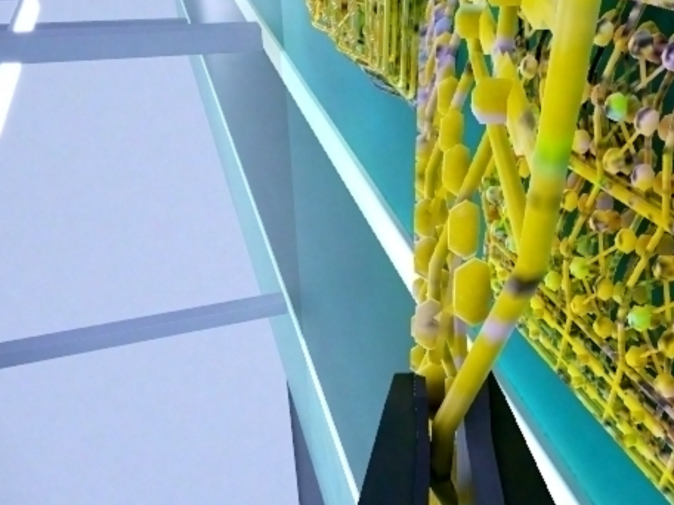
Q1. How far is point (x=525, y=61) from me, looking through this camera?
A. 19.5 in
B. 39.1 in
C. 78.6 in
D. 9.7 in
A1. D. 9.7 in

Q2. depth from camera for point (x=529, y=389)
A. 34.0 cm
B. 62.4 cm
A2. A. 34.0 cm

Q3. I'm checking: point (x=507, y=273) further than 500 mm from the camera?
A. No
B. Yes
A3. A. No

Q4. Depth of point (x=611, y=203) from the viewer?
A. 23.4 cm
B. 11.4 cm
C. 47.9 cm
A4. A. 23.4 cm

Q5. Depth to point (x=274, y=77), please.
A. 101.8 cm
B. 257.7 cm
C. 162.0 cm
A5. A. 101.8 cm

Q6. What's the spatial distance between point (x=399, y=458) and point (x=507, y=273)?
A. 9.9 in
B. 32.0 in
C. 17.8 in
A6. A. 9.9 in

